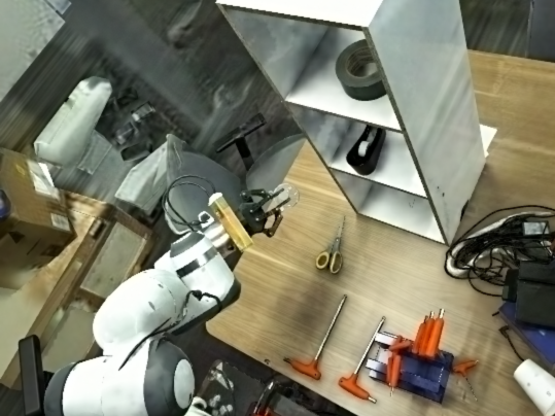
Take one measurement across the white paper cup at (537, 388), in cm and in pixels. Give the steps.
Actual span ≈ 7.4 cm
Edges: (529, 397), (551, 374)
Apparent span = √((551 − 529)² + (397 − 374)²) = 32 px
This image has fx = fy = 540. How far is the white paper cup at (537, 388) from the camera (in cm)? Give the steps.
Depth = focal length × actual span / apparent span = 540 × 7.4 / 32 = 124.9 cm
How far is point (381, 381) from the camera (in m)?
1.406
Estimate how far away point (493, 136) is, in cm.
169.0
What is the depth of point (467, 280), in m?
1.496
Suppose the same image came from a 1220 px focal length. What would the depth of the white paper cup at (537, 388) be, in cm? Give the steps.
Depth = focal length × actual span / apparent span = 1220 × 7.4 / 32 = 282.1 cm
